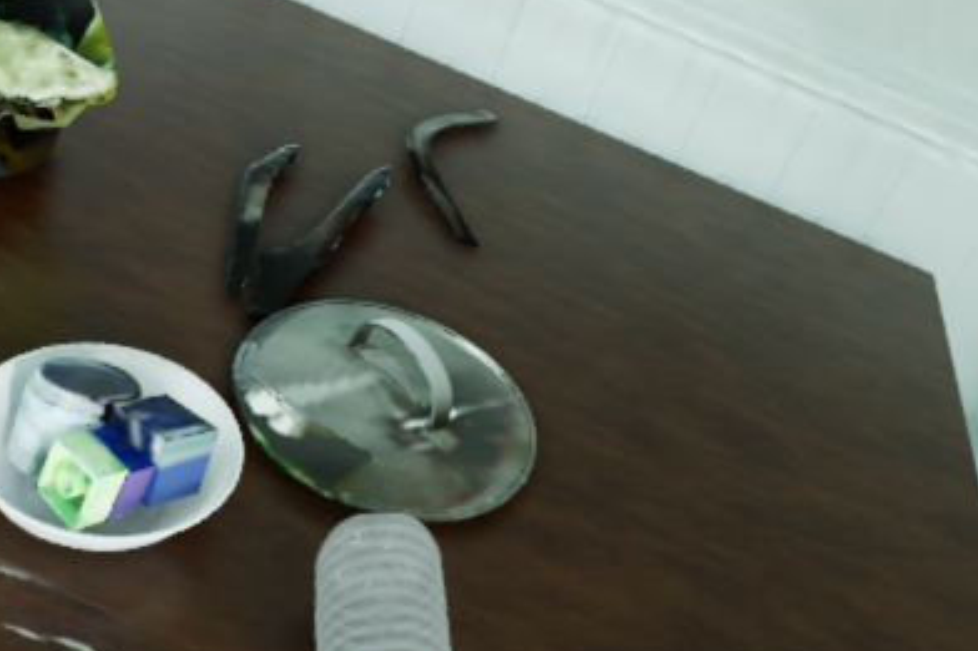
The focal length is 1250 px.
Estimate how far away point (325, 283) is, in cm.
85.9
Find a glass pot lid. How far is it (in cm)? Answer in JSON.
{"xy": [375, 417], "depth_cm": 72.5}
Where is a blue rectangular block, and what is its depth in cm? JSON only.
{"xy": [168, 432], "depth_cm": 60.0}
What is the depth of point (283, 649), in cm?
59.5
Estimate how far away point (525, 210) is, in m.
1.046
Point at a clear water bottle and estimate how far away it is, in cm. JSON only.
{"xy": [377, 557], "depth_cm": 58.3}
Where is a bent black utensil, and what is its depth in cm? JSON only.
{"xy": [430, 170], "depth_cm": 101.7}
